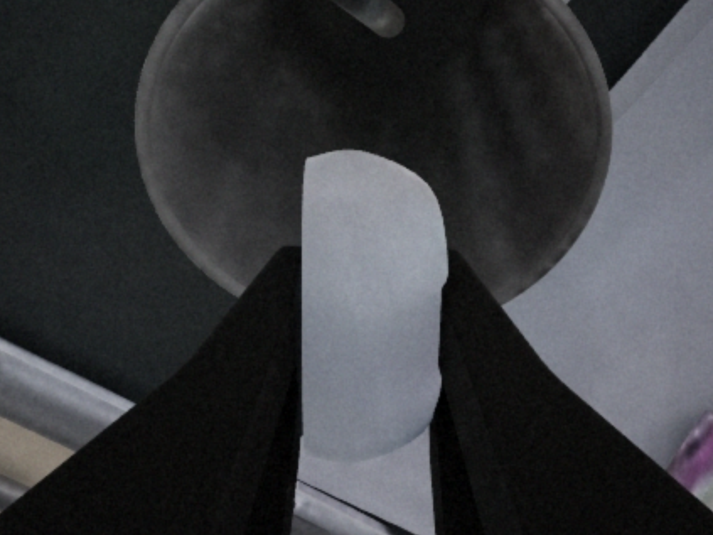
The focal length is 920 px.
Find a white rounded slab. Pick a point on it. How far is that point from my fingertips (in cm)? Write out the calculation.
Where the fingertips would meet: pixel (368, 284), depth ≈ 11.7 cm
White rounded slab: pixel (363, 259), depth ≈ 9.5 cm
Forward = object depth - fingertip depth = 9.5 - 11.7 = -2.2 cm
Right of the fingertips ≈ -0.1 cm
Down from the fingertips ≈ -0.6 cm
Straight-line distance = √(forward² + right² + down²) = √((-2.2)² + (-0.1)² + (-0.6)²) = 2.3 cm
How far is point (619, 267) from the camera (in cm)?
29.2
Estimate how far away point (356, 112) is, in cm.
24.3
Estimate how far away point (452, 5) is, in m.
0.25
